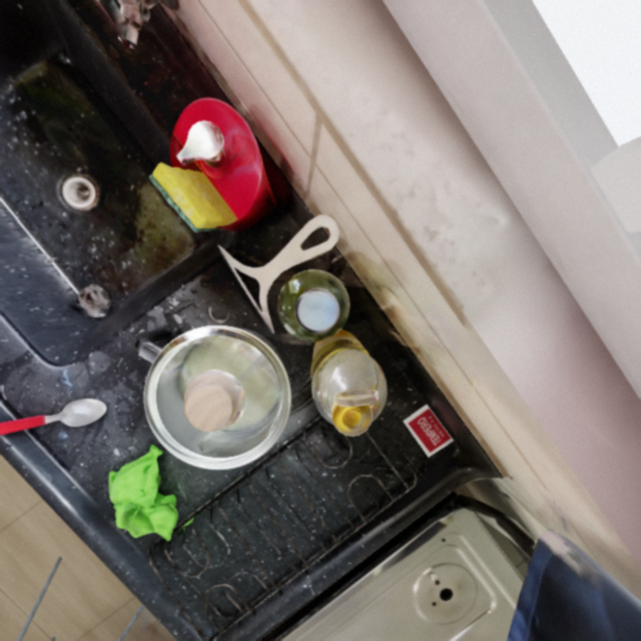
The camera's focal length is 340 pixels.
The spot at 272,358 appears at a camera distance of 40.6 cm.
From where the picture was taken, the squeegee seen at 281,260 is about 43.0 cm away.
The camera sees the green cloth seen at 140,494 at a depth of 48.1 cm.
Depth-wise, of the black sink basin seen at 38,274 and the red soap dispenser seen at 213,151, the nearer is the red soap dispenser.
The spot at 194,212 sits 38.1 cm from the camera.
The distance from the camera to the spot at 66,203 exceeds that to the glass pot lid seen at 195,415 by 23.5 cm.
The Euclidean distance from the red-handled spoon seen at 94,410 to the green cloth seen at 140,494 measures 14.8 cm.
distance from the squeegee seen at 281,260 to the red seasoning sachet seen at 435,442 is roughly 38.7 cm
